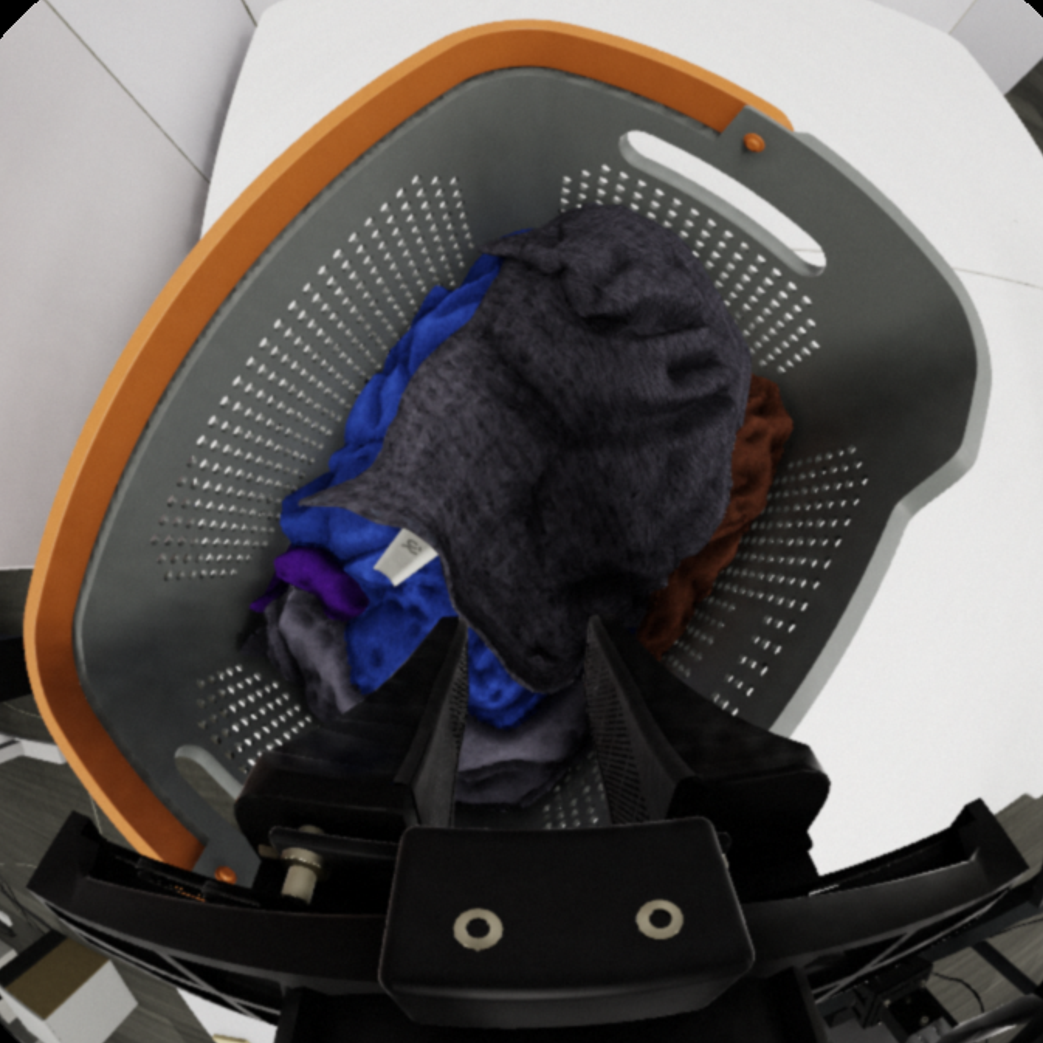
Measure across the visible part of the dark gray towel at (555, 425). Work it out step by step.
Actual size: about 17.7 cm
Opposite edges: (446, 338), (705, 545)
Size in the image = sqrt((705 - 446)^2 + (545 - 338)^2) = 332 px
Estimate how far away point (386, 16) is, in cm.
34.0
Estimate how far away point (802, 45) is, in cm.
33.5
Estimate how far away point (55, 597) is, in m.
0.13
